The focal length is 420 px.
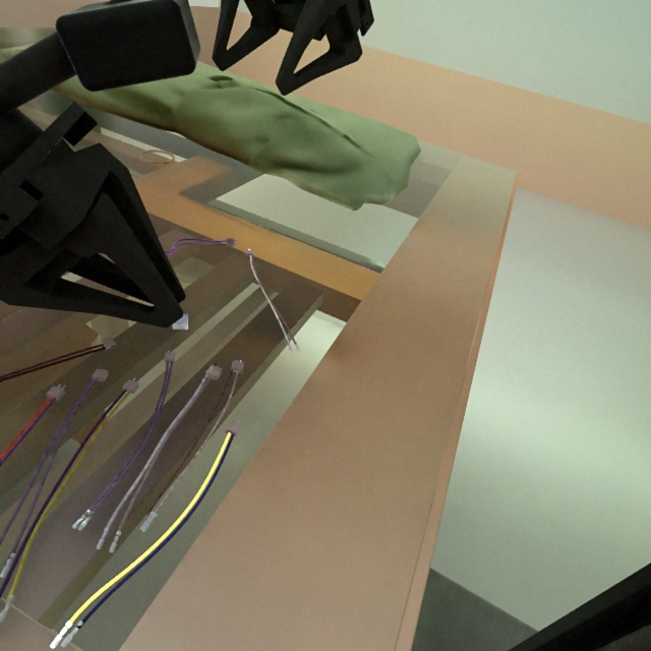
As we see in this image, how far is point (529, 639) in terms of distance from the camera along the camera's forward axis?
1.264ft

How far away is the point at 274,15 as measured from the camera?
1.248ft

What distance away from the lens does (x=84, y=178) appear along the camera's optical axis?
0.183 meters

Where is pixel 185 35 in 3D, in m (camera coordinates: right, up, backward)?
(-0.049, 0.101, -0.148)

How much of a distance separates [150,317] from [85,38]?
0.129 metres

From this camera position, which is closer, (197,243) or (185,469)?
(185,469)

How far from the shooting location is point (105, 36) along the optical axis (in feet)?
0.468

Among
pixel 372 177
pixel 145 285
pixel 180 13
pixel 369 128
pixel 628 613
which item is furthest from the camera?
pixel 369 128

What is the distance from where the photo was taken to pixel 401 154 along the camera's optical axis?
50.8 cm

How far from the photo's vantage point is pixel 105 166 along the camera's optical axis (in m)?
0.200

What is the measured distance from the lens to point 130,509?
6.45 inches

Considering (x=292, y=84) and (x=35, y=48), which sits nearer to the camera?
(x=35, y=48)

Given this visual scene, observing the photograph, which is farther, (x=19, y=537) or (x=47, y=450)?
(x=47, y=450)

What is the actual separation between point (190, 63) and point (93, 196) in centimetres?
6.8

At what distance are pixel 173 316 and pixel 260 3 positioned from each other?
0.985ft

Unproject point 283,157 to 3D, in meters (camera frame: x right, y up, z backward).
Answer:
(-0.043, 0.171, -0.431)

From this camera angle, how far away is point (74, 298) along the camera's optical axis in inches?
8.13

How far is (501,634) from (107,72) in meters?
0.847

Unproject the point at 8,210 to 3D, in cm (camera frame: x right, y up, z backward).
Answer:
(-10.8, 4.0, -14.6)

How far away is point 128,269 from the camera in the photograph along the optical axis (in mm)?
202

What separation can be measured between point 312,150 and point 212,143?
0.115 metres

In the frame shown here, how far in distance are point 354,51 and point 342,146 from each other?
106 mm

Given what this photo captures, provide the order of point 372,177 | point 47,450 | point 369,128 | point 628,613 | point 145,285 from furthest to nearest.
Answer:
point 369,128 → point 372,177 → point 628,613 → point 145,285 → point 47,450
